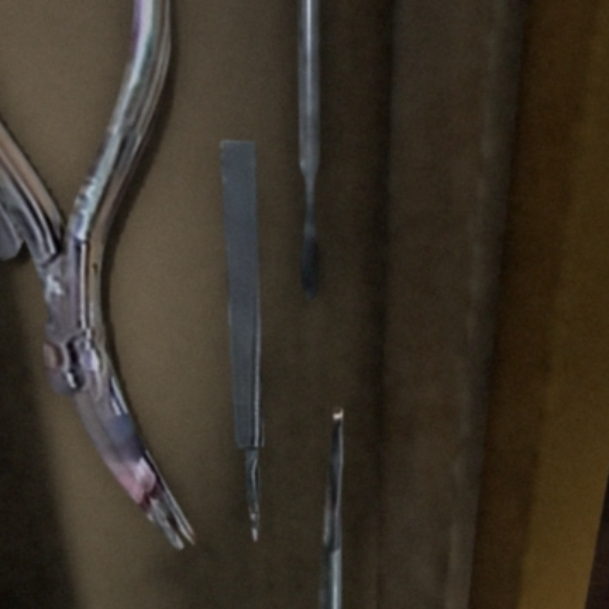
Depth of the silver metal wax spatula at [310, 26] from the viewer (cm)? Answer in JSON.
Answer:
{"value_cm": 11.4}
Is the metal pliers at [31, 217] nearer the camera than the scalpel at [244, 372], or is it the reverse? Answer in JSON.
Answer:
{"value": "metal pliers"}
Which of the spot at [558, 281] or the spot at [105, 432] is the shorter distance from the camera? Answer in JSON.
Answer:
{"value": "spot at [558, 281]"}
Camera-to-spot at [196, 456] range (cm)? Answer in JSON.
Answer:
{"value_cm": 14.3}
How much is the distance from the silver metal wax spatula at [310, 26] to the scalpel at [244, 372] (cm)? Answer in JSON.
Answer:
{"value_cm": 9.9}
